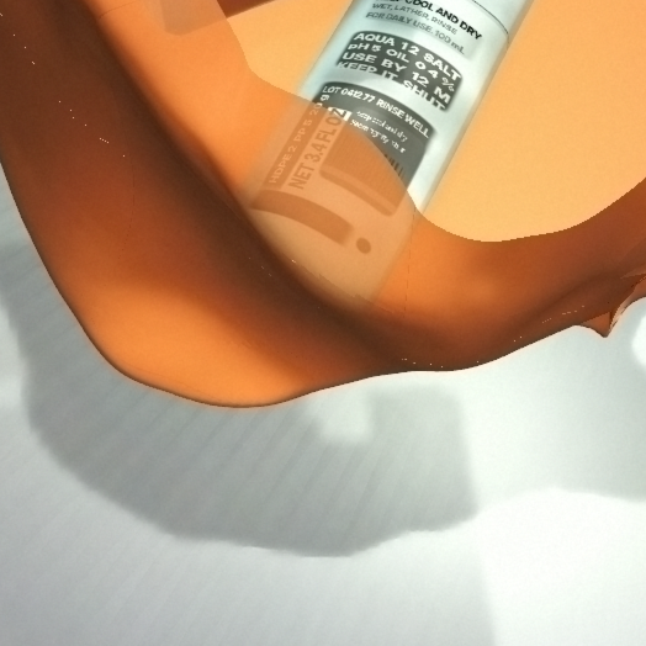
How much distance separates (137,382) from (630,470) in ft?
0.417

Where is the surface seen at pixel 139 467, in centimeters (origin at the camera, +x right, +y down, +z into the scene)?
(-4.6, 3.6, 25.2)

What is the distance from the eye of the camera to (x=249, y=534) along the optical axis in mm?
245

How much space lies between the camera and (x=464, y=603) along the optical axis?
0.238 meters

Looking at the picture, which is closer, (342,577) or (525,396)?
(342,577)

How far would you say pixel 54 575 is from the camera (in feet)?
0.788

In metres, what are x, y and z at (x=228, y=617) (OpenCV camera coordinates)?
(-0.022, 0.069, 0.236)

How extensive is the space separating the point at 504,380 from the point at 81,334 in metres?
0.112

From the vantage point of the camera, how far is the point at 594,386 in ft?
0.858

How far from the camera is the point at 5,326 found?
268mm

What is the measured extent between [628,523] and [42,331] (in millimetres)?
158

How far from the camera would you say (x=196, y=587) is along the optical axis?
239 millimetres

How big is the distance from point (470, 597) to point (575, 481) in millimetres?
40

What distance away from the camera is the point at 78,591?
0.783 feet

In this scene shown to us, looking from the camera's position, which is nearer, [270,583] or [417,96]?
[270,583]

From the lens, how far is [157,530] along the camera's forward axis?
0.245 metres

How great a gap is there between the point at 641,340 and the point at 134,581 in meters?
0.144

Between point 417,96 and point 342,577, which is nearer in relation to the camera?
point 342,577

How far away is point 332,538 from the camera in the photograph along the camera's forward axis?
0.244 meters

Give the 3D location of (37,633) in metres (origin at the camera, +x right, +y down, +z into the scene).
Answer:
(-0.067, 0.073, 0.234)
